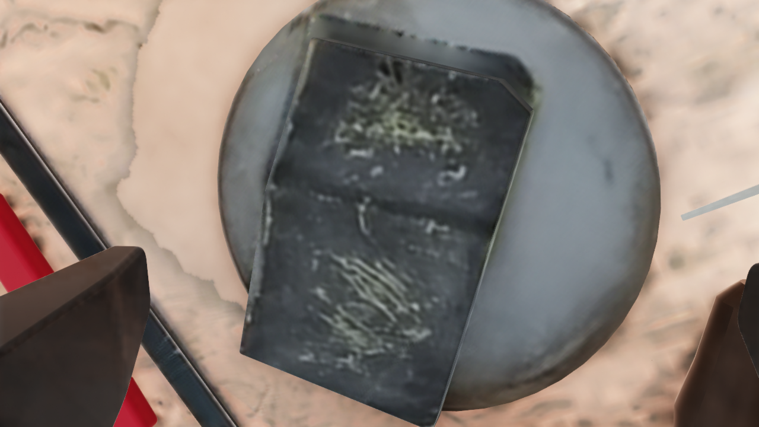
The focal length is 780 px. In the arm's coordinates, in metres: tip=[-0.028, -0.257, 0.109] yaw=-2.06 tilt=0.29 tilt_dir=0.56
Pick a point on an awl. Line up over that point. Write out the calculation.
Awl: pixel (733, 198)
Going straight down, the gripper lands at: (509, 150)
Offset right in the image ≈ 0.061 m
Offset up in the image ≈ -0.010 m
Image right, in the arm's axes = (cos(yaw), sin(yaw)) = (cos(-2.06), sin(-2.06)) = (-0.470, -0.883)
Image up, in the arm's axes = (-sin(yaw), cos(yaw)) = (0.883, -0.470)
Move = offset right × image right + offset up × image up = 0.061 × (-0.470, -0.883) + (-0.010) × (0.883, -0.470) = (-0.037, -0.049) m
Target = tip + move = (-0.028, -0.257) + (-0.037, -0.049) = (-0.065, -0.306) m
Distance to move = √((-0.037)² + (-0.049)²) = 0.061 m
Lined up already (within 0.02 m)? 0.061 ≥ 0.02, so no
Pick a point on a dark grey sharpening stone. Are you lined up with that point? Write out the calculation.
Dark grey sharpening stone: pixel (415, 255)
Going straight down, the gripper lands at: (509, 150)
Offset right in the image ≈ -0.024 m
Offset up in the image ≈ -0.033 m
Image right, in the arm's axes = (cos(yaw), sin(yaw)) = (cos(-2.06), sin(-2.06)) = (-0.470, -0.883)
Image up, in the arm's axes = (-sin(yaw), cos(yaw)) = (0.883, -0.470)
Move = offset right × image right + offset up × image up = -0.024 × (-0.470, -0.883) + (-0.033) × (0.883, -0.470) = (-0.018, 0.037) m
Target = tip + move = (-0.028, -0.257) + (-0.018, 0.037) = (-0.046, -0.220) m
Distance to move = √((-0.018)² + 0.037²) = 0.041 m
Lined up (within 0.02 m)? 0.041 ≥ 0.02, so no
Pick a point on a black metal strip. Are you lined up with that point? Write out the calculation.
Black metal strip: pixel (53, 203)
Going straight down, the gripper lands at: (509, 150)
Offset right in the image ≈ -0.159 m
Offset up in the image ≈ -0.036 m
Image right, in the arm's axes = (cos(yaw), sin(yaw)) = (cos(-2.06), sin(-2.06)) = (-0.470, -0.883)
Image up, in the arm's axes = (-sin(yaw), cos(yaw)) = (0.883, -0.470)
Move = offset right × image right + offset up × image up = -0.159 × (-0.470, -0.883) + (-0.036) × (0.883, -0.470) = (0.043, 0.157) m
Target = tip + move = (-0.028, -0.257) + (0.043, 0.157) = (0.015, -0.100) m
Distance to move = √(0.043² + 0.157²) = 0.163 m
Lined up (within 0.02 m)? 0.163 ≥ 0.02, so no
